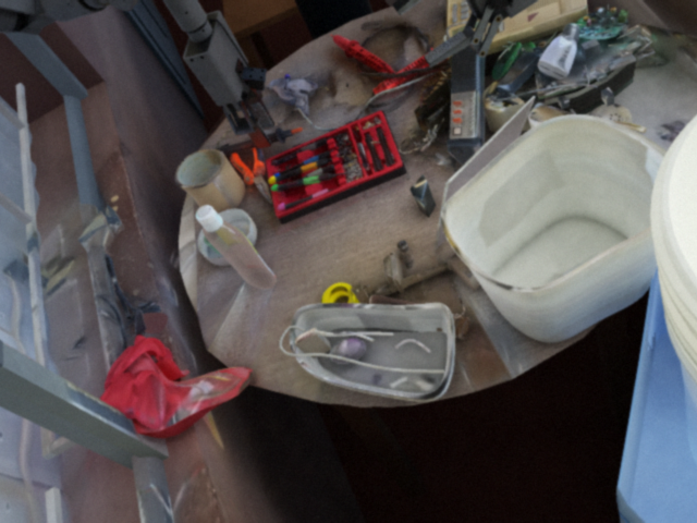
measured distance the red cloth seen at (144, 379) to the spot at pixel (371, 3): 214 cm
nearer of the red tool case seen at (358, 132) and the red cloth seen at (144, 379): the red cloth
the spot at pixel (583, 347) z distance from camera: 150 cm
